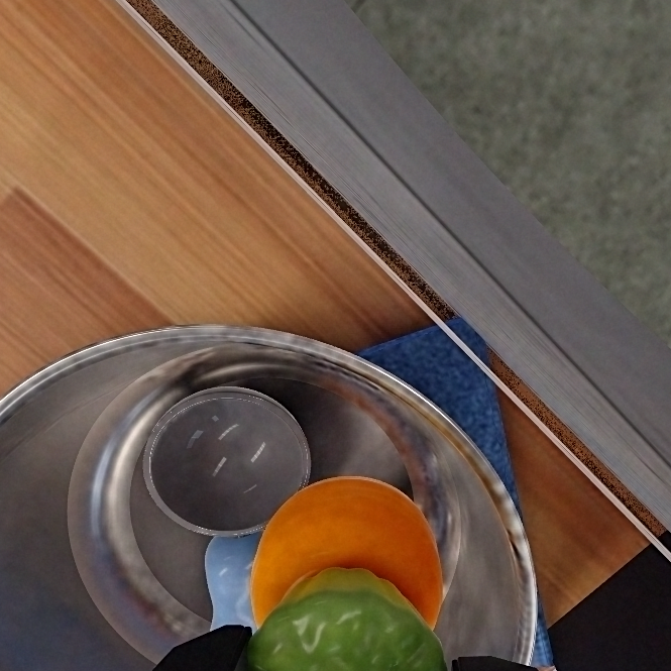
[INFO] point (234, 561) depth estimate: 14 centimeters.
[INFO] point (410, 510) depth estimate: 11 centimeters.
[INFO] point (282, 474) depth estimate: 15 centimeters.
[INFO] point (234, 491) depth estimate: 15 centimeters.
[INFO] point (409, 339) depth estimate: 15 centimeters.
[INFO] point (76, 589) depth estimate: 15 centimeters.
